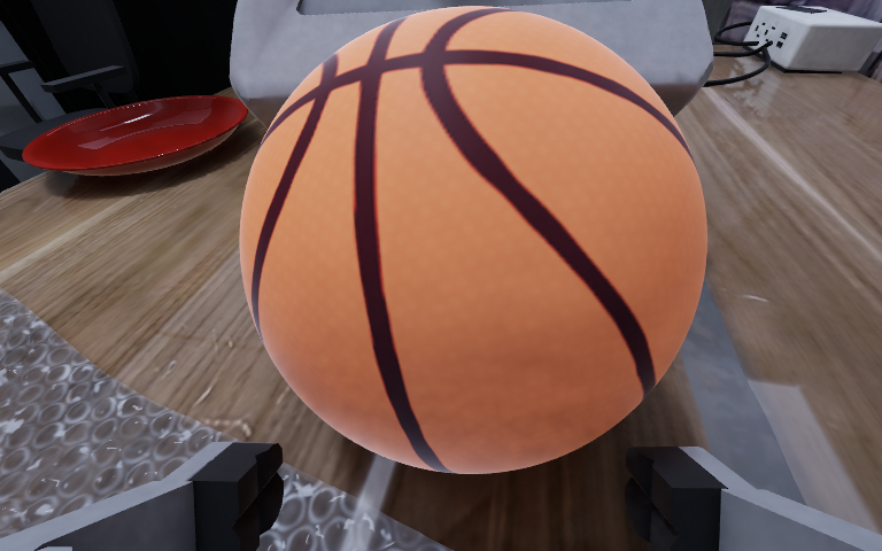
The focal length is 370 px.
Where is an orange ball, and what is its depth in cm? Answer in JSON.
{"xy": [447, 163], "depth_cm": 5.1}
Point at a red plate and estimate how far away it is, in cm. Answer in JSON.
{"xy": [118, 138], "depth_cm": 33.9}
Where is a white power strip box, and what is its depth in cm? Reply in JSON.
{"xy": [842, 44], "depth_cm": 39.0}
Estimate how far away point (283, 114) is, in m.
0.070
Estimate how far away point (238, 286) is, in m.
0.188
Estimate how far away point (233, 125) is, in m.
0.301
